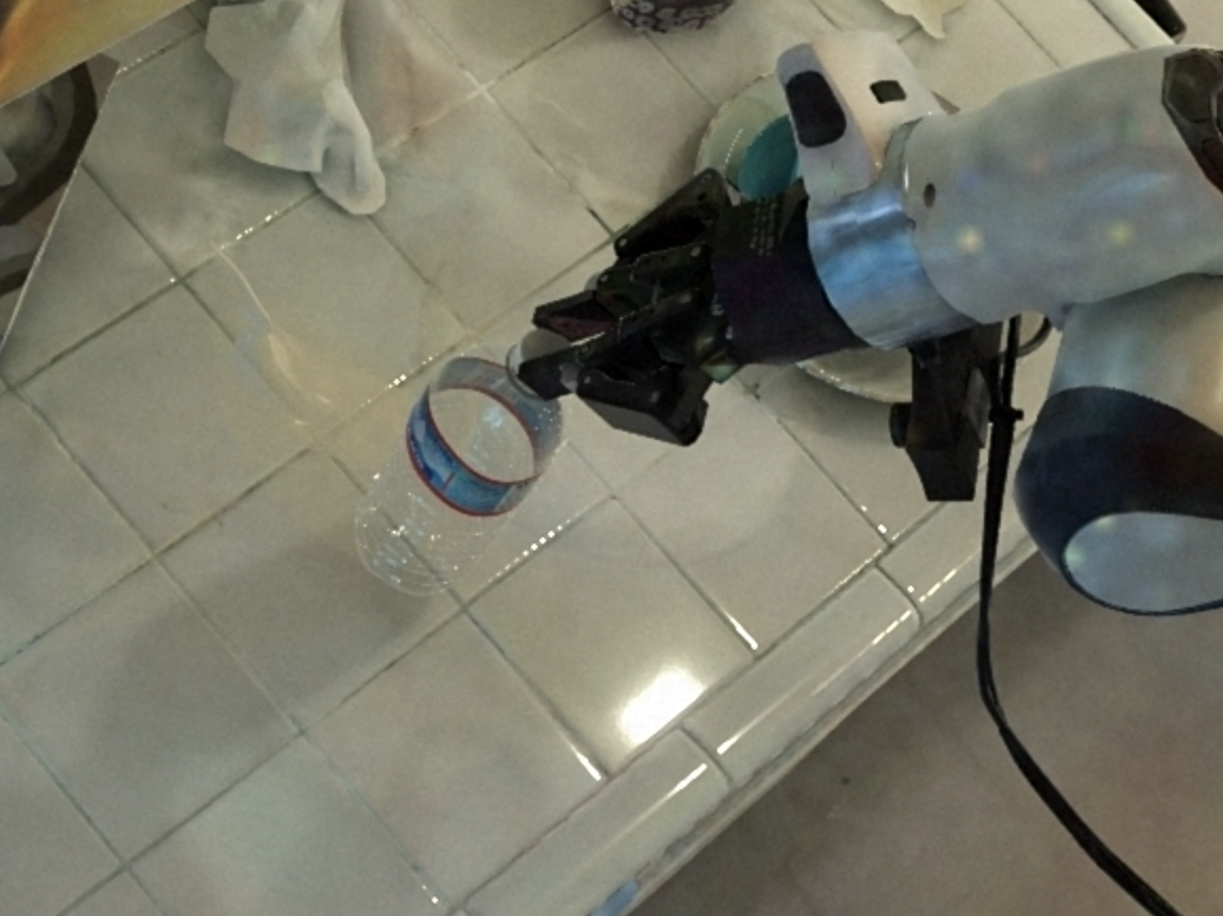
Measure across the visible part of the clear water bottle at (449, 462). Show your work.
Physical span ≈ 6.6 cm
Edge pixels: (400, 433), (522, 504)
Span in the image = √((522 − 400)² + (504 − 433)²) = 141 px
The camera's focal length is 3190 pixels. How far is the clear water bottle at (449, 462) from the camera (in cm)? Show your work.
Distance from the camera = focal length × physical span ÷ span in the image = 3190 × 6.6 ÷ 141 = 149.3 cm
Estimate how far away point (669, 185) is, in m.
1.77
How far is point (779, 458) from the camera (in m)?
1.71
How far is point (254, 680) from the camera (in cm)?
153.2
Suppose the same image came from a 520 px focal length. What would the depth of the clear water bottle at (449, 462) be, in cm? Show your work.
Distance from the camera = focal length × physical span ÷ span in the image = 520 × 6.6 ÷ 141 = 24.3 cm
